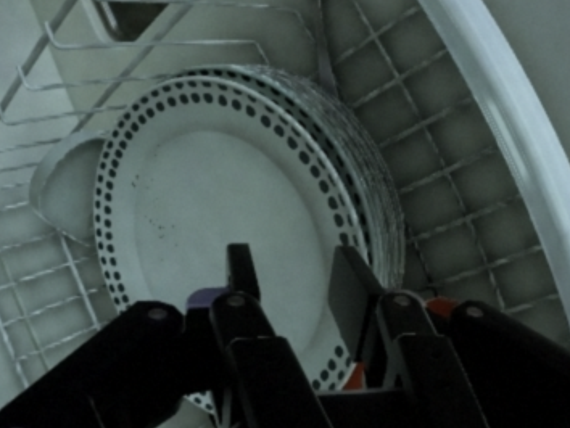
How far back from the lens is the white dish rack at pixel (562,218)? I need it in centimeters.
I'd estimate 19.7 centimetres.
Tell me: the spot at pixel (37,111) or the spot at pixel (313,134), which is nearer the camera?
The spot at pixel (313,134), I think.
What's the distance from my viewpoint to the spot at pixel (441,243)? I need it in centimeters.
Roughly 36.6 centimetres.
